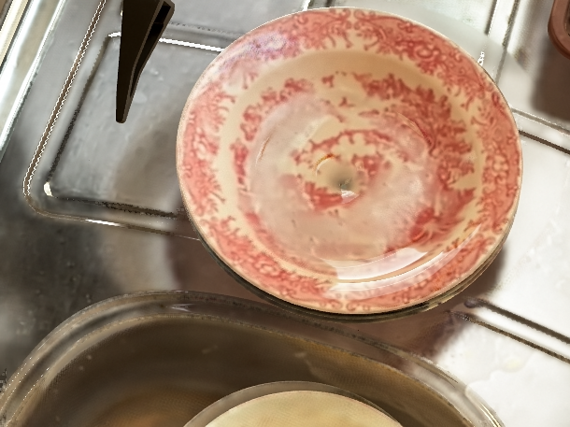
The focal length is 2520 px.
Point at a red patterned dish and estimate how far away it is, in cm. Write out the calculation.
Pixel: (401, 84)
Opposite edges: (175, 160), (523, 160)
Apparent size = 523 − 175 = 348 px
Actual size ≈ 22.9 cm
Depth = focal length × actual size / apparent size = 2520 × 22.9 / 348 = 165.8 cm
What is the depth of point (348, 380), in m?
1.691
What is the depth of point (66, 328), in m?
1.656
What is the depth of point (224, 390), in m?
1.725
